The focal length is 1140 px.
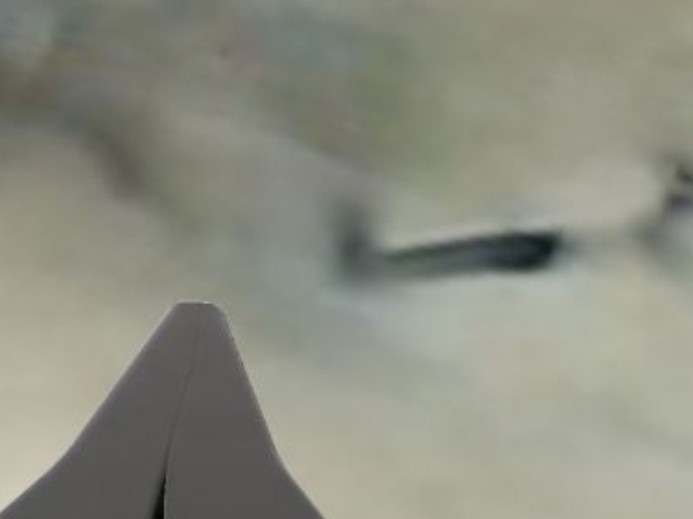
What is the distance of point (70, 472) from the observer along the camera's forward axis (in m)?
0.073

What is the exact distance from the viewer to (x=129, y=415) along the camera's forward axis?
82 mm

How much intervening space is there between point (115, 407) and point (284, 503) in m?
0.019

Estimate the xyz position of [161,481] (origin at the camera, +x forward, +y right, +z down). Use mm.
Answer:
(73, -12, 14)

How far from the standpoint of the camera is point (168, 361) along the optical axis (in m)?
0.092

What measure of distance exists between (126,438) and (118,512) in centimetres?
1.0

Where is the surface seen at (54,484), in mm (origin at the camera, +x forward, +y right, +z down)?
(71, -19, 15)

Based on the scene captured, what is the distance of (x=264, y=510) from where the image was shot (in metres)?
0.069

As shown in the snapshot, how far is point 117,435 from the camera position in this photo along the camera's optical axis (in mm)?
79

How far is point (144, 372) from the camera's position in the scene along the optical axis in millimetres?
89

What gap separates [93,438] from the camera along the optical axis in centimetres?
7.8

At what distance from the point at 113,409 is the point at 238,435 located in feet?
0.034

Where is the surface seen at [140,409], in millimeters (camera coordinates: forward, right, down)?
(83, -15, 11)

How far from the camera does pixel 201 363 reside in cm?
9.2

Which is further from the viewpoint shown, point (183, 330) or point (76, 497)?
point (183, 330)

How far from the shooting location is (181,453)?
7.6cm

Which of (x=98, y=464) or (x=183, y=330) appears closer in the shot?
(x=98, y=464)

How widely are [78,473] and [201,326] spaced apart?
0.094 feet
